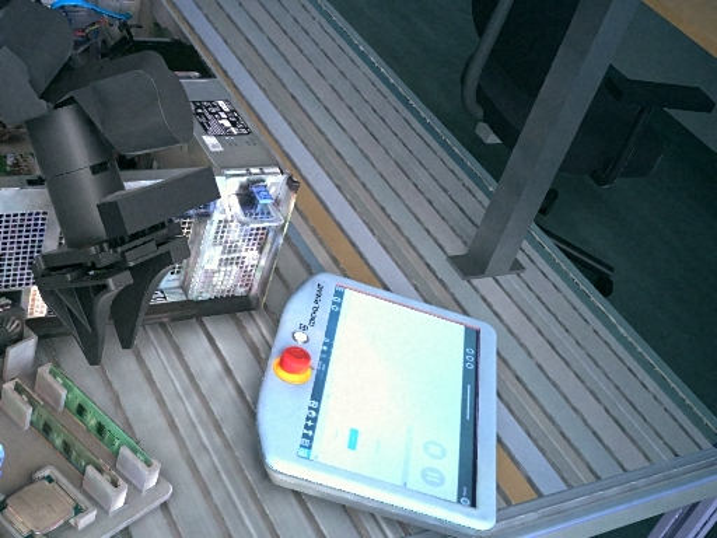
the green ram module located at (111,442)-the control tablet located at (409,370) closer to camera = the green ram module
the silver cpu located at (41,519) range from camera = 81 cm
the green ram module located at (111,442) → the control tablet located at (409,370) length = 31 cm
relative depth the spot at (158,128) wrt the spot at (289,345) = -27 cm
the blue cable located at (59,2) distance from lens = 118 cm
